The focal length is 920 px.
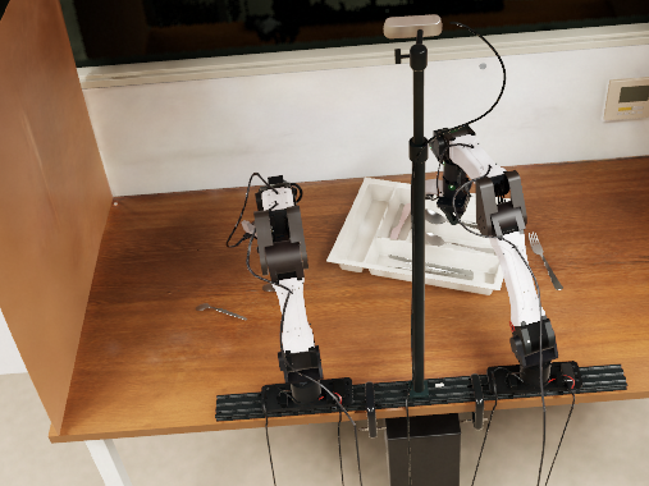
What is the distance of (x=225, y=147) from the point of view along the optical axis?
249.3cm

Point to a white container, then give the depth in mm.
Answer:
[361, 225], 2426 mm

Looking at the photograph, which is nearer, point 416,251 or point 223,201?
point 416,251

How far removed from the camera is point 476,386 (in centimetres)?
196.6

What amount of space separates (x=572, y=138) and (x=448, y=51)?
17.96 inches

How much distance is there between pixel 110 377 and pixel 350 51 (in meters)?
0.991

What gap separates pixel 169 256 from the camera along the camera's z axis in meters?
2.406

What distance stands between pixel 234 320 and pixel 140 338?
0.229 metres

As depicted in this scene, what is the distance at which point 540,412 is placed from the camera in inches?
111.35

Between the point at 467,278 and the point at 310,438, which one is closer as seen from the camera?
the point at 467,278

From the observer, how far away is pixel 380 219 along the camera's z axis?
95.98 inches

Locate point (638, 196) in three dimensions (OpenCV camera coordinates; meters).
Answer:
(0.837, -0.125, 2.419)

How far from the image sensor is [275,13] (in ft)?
7.470

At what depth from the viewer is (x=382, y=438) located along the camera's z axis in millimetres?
2813

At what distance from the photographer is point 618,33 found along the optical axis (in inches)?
90.03

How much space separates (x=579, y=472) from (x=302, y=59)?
1437 mm

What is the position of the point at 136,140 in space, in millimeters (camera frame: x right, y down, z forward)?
(-501, -274, 2470)

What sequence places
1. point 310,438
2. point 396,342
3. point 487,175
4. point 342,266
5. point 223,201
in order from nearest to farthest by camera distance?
point 487,175
point 396,342
point 342,266
point 223,201
point 310,438
